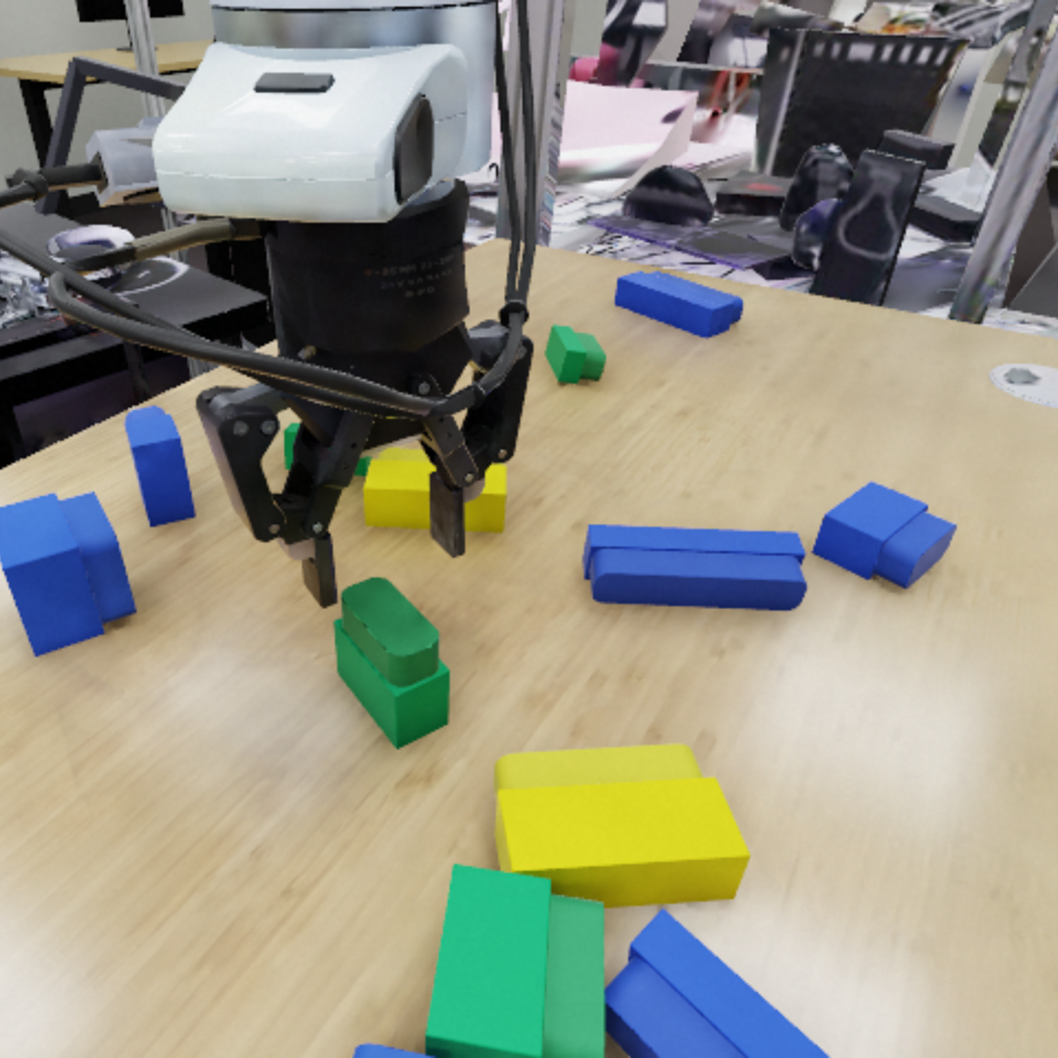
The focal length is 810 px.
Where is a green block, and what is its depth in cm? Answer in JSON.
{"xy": [373, 624], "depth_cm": 39.1}
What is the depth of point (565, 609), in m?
0.49
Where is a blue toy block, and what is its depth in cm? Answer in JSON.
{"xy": [89, 580], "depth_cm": 44.9}
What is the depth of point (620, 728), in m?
0.41
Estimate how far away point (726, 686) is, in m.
0.44
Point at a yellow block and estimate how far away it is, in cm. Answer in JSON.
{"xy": [563, 832], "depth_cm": 32.9}
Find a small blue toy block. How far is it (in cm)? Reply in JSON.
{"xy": [878, 543], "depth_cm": 49.7}
